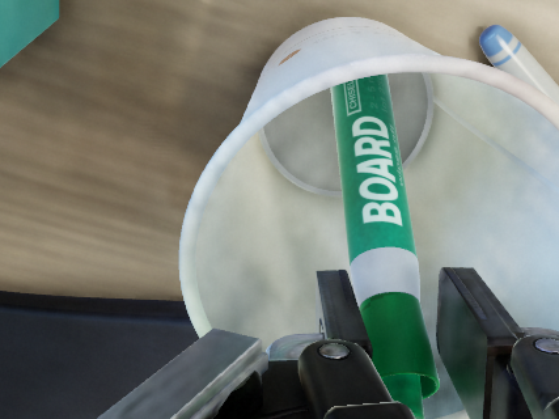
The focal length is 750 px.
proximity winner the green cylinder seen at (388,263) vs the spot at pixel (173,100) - the green cylinder seen at (388,263)
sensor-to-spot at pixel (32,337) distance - 268 mm
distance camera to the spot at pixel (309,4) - 238 mm
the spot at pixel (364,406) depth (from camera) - 102 mm
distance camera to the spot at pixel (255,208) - 220 mm
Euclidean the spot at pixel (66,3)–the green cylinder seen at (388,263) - 134 mm
